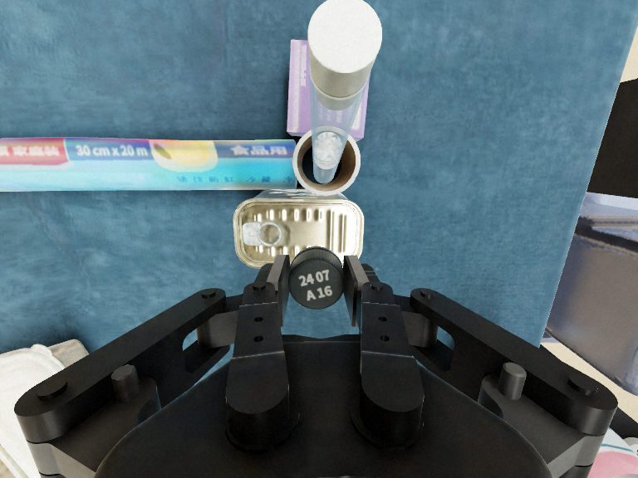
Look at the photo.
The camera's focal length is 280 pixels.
Question: Along the viewing direction, how far away is the clear cylinder at (327, 138)? Answer in a sentence.
Answer: That's 132 mm.

Question: How far is the long blue roll at (47, 166) from me, looking through this camera? Tell me briefly.
Answer: 233 mm from the camera.

Question: distance between the white tube at (350, 167) and the long blue roll at (47, 166)? Tell me briefly.
Answer: Estimated: 255 mm.

Question: Which is the more distant of point (374, 343) and the white tube at (350, 167)? Answer in a sentence.
Answer: I'd go with the white tube at (350, 167).

Question: How far does point (506, 395) lie from the point of view of this shot? Answer in a sentence.
Answer: The camera is 70 mm from point (506, 395).

Question: What is the distance between the camera and point (71, 232)? Answer in a sentence.
Answer: I'd estimate 293 mm.

Question: the depth at point (182, 66)? Tell me briefly.
Answer: Maybe 252 mm.

Question: Please report the distance between the lens and point (244, 16). Answer in a sentence.
Answer: The depth is 242 mm.

